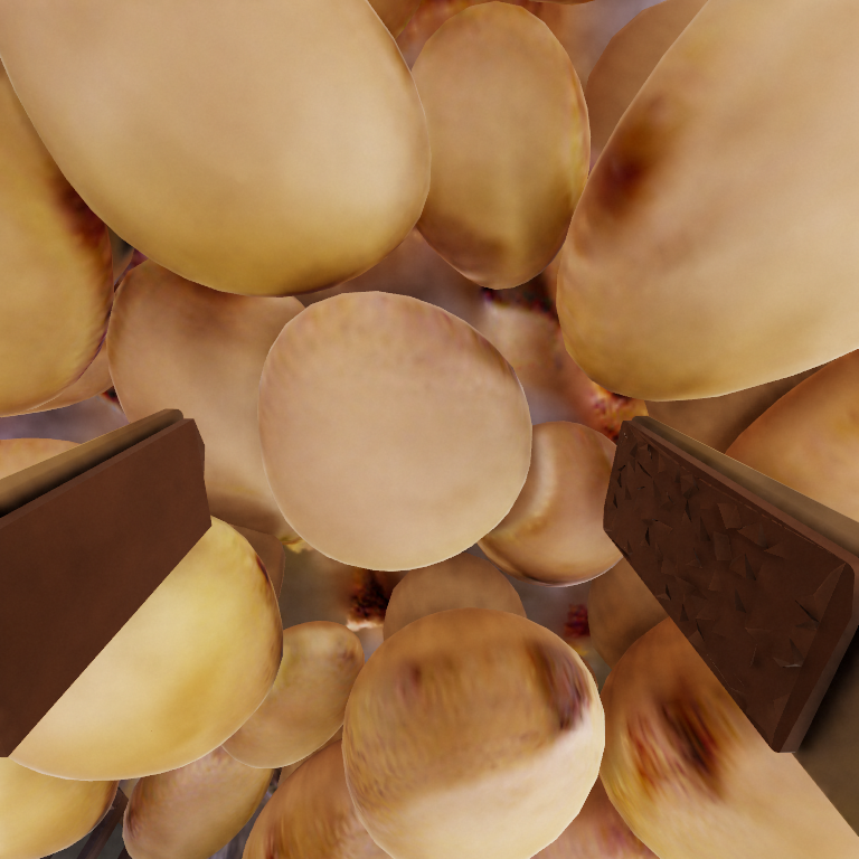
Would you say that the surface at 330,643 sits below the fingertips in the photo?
Yes.
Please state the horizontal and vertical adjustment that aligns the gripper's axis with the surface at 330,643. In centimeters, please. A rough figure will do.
3 centimeters left / 8 centimeters down.
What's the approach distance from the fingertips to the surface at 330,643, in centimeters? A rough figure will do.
3 centimeters.
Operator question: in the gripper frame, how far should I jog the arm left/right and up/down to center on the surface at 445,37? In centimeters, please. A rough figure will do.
1 centimeter right / 9 centimeters up.
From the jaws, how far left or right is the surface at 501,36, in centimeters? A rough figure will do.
2 centimeters right.
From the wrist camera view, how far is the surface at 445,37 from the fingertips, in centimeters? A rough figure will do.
9 centimeters.
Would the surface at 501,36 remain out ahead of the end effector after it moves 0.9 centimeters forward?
Yes.
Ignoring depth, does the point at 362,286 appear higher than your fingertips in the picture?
Yes.
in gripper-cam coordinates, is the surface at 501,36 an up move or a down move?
Up.
